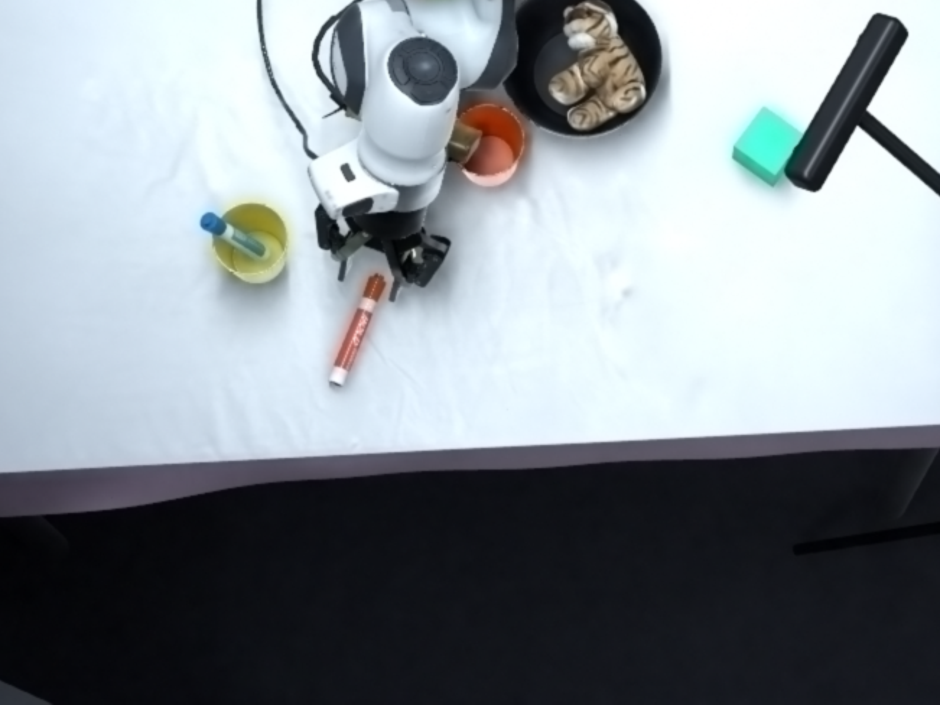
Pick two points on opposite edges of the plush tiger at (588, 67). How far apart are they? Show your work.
True size ≈ 12.5 cm
Opposite edges: (563, 13), (612, 118)
Apparent size = √((612 − 563)² + (118 − 13)²) = 116 px
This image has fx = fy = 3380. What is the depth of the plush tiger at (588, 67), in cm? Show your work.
Distance from the camera = focal length × true size / apparent size = 3380 × 12.5 / 116 = 364.2 cm
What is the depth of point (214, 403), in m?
3.445
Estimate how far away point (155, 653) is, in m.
4.331
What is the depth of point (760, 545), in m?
4.381
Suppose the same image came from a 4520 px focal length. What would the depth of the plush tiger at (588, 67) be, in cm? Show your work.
Distance from the camera = focal length × true size / apparent size = 4520 × 12.5 / 116 = 487.1 cm
